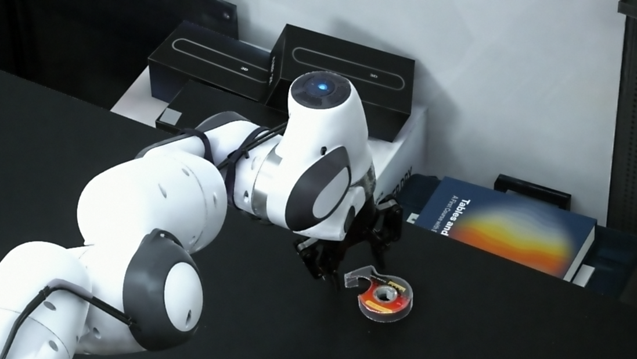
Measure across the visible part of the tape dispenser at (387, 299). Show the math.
Actual size ≈ 9.4 cm
Opposite edges: (345, 281), (411, 309)
Size in the image = √((411 - 345)² + (309 - 281)²) = 72 px
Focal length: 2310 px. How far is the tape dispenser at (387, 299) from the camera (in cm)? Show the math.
Distance from the camera = focal length · actual size / size in the image = 2310 · 9.4 / 72 = 301.6 cm
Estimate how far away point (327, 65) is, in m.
3.33
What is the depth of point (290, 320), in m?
2.88
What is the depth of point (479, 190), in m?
3.36
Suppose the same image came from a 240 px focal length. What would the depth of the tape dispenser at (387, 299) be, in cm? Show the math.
Distance from the camera = focal length · actual size / size in the image = 240 · 9.4 / 72 = 31.3 cm
